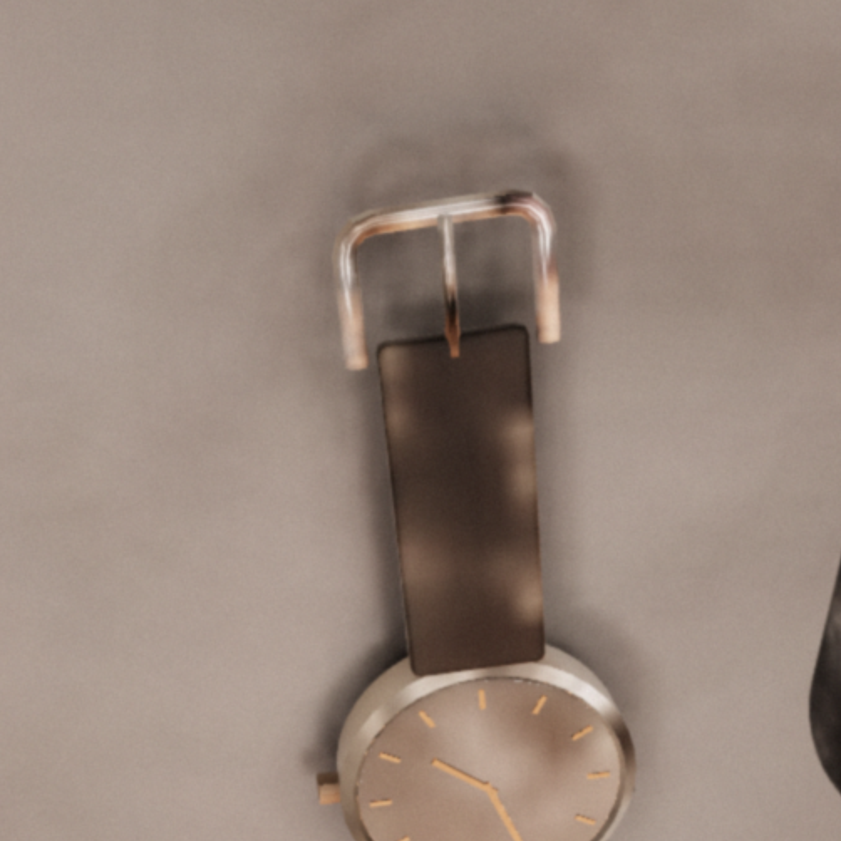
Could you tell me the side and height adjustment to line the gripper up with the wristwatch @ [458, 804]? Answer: 19 mm to the right / 56 mm down
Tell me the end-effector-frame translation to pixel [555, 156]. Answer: 25 mm to the right / 18 mm up / 56 mm forward
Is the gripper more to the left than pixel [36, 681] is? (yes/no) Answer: No
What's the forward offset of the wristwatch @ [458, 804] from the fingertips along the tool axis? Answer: 47 mm
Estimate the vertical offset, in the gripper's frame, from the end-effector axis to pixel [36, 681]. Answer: 43 mm down
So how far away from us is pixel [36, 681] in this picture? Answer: 131 mm
